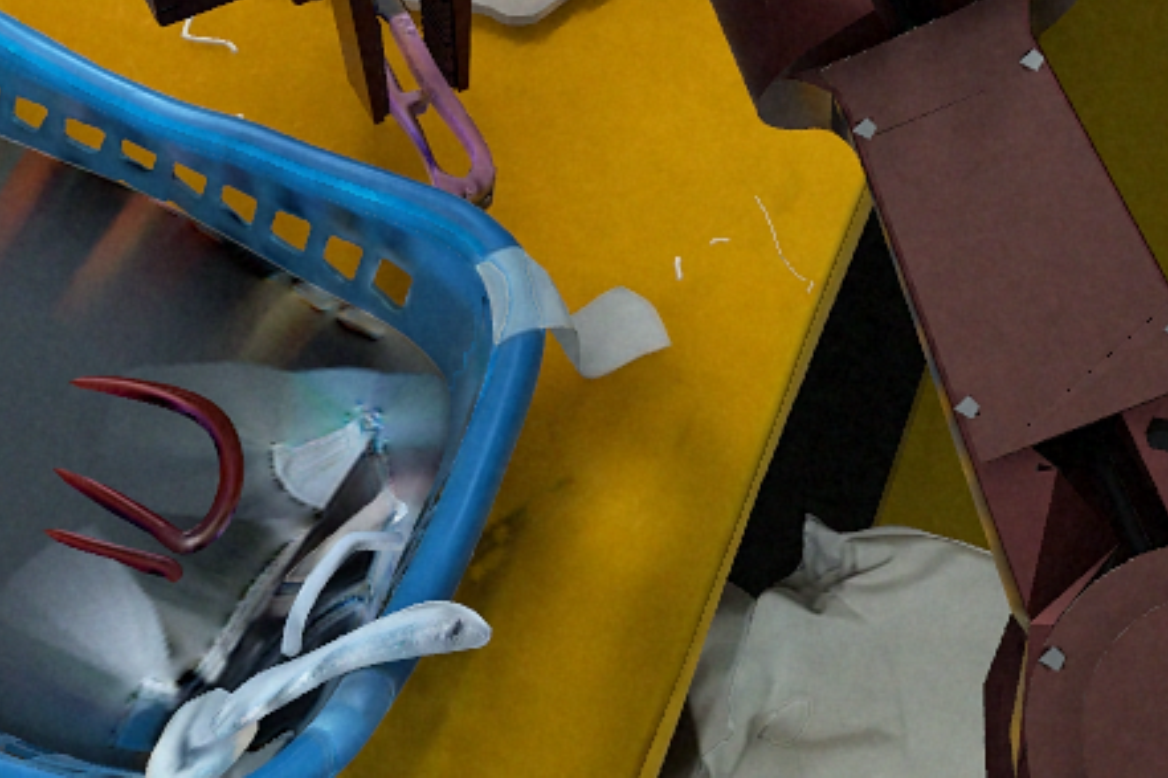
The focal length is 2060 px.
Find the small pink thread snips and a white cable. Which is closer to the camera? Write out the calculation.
Small pink thread snips: at (435, 86), depth ≈ 66.5 cm
White cable: at (345, 551), depth ≈ 55.8 cm
Compare the depths: 55.8 < 66.5
Answer: white cable
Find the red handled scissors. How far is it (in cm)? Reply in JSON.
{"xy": [186, 406], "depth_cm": 61.4}
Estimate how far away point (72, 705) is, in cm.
57.1
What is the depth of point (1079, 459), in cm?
34.9
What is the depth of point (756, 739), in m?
0.848
